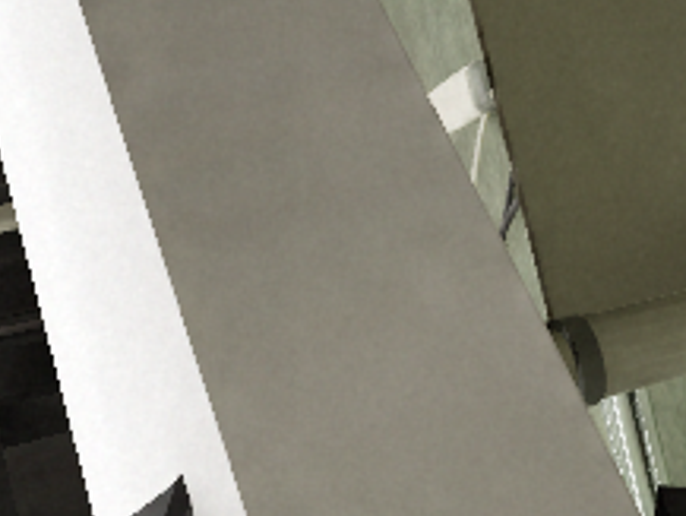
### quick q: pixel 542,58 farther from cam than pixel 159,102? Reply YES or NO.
YES.

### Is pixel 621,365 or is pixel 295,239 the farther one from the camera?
Pixel 621,365 is deeper.

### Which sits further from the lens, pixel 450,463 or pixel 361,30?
That's pixel 361,30.

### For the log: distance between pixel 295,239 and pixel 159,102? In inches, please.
About 0.6 in apart.

